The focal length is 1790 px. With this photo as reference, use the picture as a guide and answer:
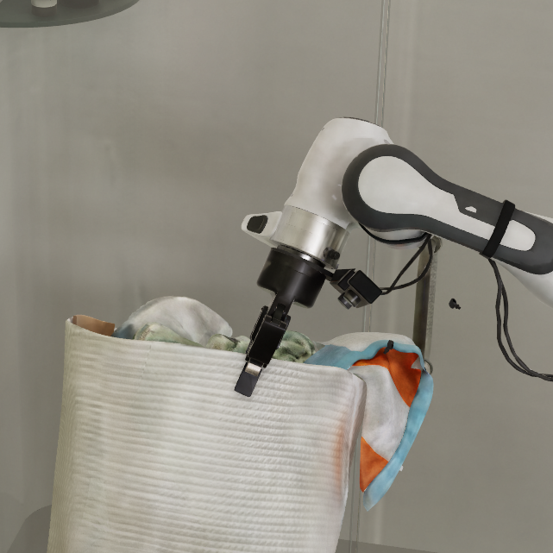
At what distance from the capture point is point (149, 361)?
2156 mm

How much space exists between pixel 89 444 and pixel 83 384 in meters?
0.075

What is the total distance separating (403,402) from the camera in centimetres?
233.6

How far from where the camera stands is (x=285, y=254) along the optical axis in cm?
212.5

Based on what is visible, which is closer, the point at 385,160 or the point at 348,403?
the point at 385,160

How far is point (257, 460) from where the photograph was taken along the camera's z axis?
2.153 m

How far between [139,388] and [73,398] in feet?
0.355

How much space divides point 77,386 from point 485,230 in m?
0.557

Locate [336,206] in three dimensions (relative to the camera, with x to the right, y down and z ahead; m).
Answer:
(0.072, -0.083, 2.127)

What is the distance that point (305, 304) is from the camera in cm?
213.1

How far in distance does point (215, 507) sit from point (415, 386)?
1.191ft

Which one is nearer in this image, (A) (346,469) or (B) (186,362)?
(B) (186,362)

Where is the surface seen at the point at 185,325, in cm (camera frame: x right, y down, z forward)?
(-12.3, 6.6, 239.9)

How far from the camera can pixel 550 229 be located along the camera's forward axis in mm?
2008

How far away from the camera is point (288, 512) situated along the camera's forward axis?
2184 mm

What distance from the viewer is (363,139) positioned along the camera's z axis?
2133 millimetres

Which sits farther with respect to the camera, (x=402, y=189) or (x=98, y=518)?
(x=98, y=518)

